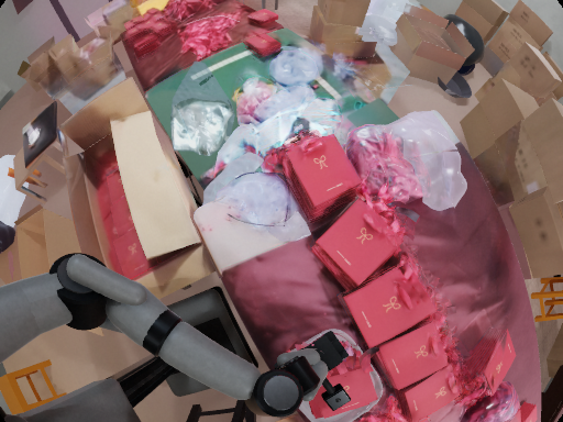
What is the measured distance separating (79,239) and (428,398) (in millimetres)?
1220

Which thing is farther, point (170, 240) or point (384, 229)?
point (170, 240)

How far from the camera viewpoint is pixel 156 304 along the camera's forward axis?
0.251 meters

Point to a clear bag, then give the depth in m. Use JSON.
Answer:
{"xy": [260, 90], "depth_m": 0.923}

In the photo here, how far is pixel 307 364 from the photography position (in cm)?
29.4

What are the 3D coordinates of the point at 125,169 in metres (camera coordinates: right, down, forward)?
(-0.501, -0.133, 0.650)

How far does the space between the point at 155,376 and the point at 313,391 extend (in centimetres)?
70.6

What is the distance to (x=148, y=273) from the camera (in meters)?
0.619

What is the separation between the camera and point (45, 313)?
0.498 feet

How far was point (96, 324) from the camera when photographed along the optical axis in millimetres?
217

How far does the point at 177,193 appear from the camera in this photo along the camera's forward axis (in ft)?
2.181

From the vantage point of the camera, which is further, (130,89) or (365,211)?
(130,89)

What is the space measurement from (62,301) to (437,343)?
0.688 metres

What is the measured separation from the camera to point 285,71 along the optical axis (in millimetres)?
1001

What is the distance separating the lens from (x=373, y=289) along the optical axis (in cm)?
47.7

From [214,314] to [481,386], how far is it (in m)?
1.094

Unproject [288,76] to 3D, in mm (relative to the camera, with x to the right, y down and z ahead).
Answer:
(34, -633, 1003)

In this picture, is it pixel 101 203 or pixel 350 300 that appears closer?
pixel 350 300
